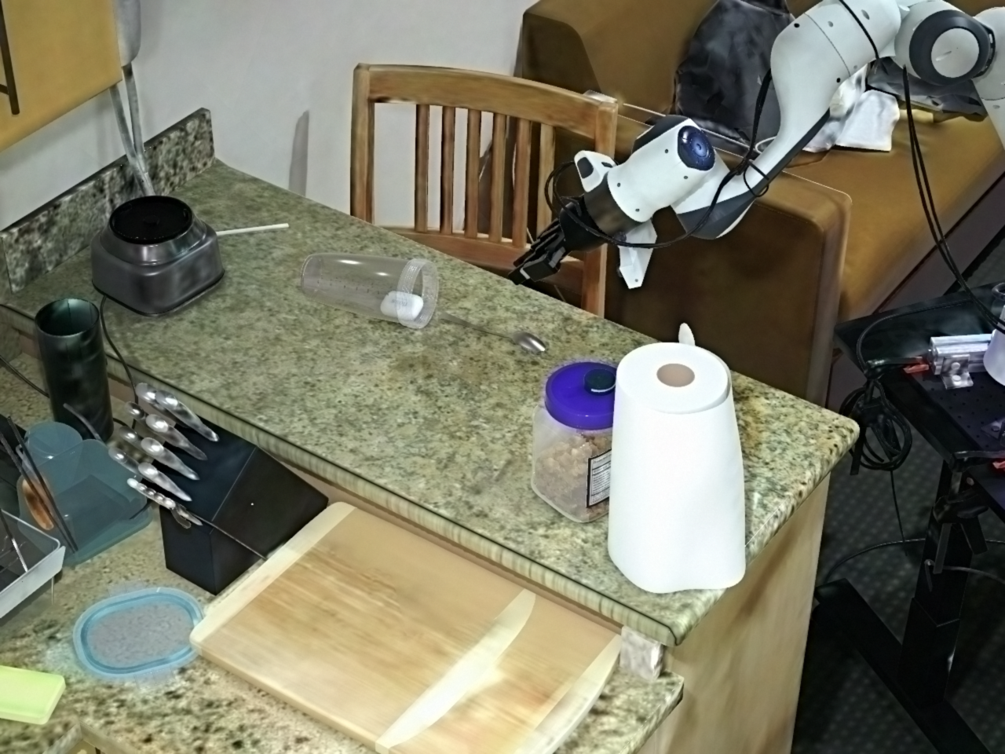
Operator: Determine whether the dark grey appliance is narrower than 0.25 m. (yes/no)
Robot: Yes
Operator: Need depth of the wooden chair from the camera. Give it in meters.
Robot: 3.32 m
